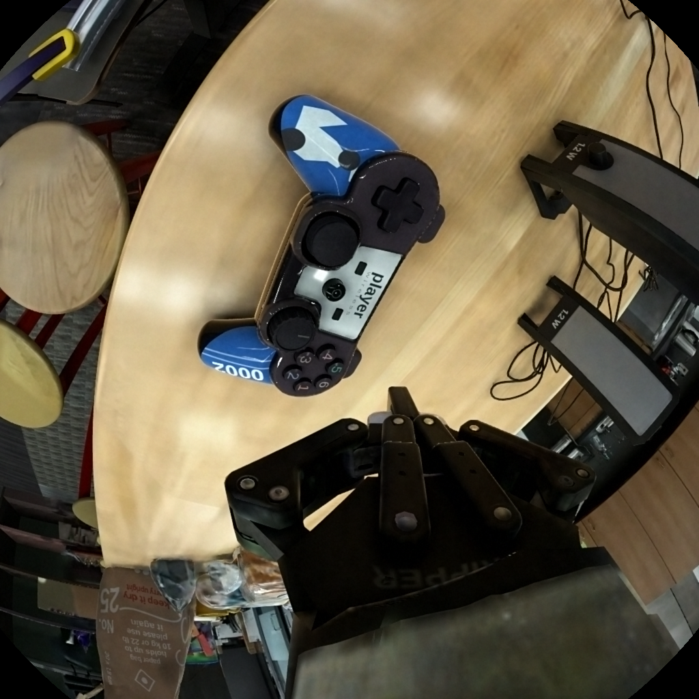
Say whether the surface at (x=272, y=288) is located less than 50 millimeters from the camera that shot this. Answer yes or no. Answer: No
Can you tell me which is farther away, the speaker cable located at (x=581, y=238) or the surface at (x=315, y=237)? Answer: The speaker cable located at (x=581, y=238)
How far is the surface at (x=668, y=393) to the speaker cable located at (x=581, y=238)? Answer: 167 millimeters
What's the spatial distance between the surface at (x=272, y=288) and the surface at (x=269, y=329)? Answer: 18 millimeters
